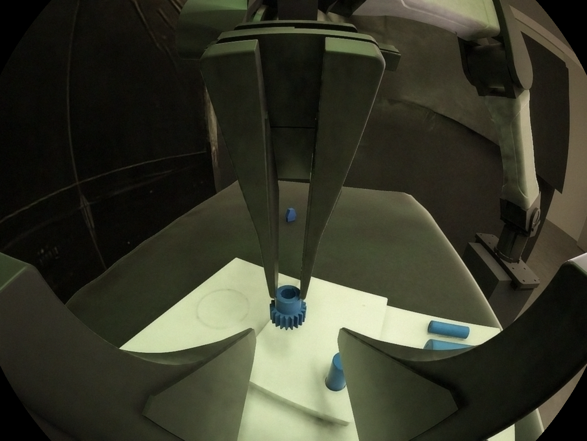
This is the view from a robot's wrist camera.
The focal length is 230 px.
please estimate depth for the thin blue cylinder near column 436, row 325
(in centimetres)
18.7 centimetres.
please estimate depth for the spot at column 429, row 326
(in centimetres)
19.4 centimetres.
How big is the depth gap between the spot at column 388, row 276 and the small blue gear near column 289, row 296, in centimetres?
17.2 centimetres.
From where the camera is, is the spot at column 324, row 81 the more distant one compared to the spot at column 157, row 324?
No.
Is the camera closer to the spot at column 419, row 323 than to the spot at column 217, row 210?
Yes.
